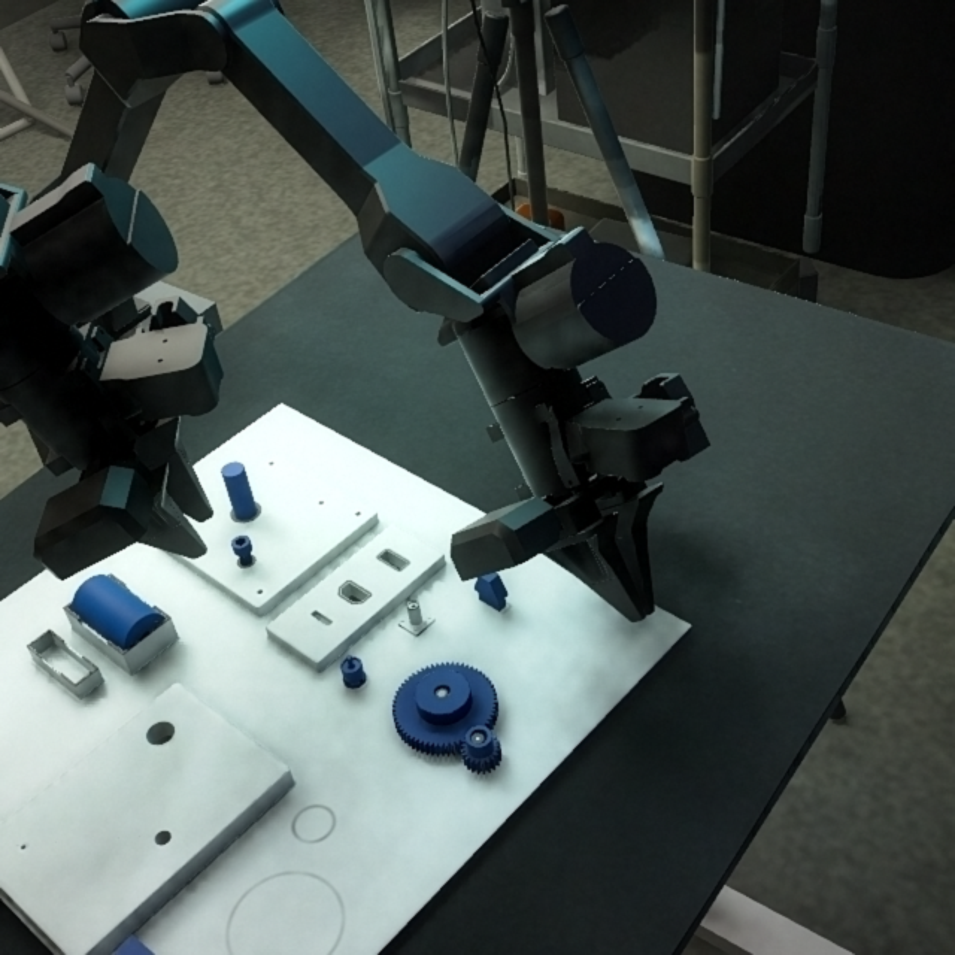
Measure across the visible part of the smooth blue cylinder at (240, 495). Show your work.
True span ≈ 4.3 cm
Edges: (230, 462), (247, 519)
Span in pixels = sqrt((247 - 230)^2 + (519 - 462)^2) = 59 px
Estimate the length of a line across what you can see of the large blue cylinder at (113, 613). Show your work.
True span ≈ 3.2 cm
Edges: (99, 633), (129, 592)
Span in pixels = sqrt((129 - 99)^2 + (633 - 592)^2) = 51 px
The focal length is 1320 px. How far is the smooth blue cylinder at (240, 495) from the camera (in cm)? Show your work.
Depth = focal length * true span / span in pixels = 1320 * 4.3 / 59 = 96.2 cm
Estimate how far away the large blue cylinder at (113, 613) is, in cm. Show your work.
Depth = focal length * true span / span in pixels = 1320 * 3.2 / 51 = 82.8 cm
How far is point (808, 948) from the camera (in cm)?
152.9
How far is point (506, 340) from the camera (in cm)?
76.5
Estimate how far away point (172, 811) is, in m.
0.732
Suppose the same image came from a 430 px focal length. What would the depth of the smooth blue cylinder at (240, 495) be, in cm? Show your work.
Depth = focal length * true span / span in pixels = 430 * 4.3 / 59 = 31.3 cm
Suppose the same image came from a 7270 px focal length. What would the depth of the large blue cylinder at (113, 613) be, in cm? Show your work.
Depth = focal length * true span / span in pixels = 7270 * 3.2 / 51 = 456.2 cm
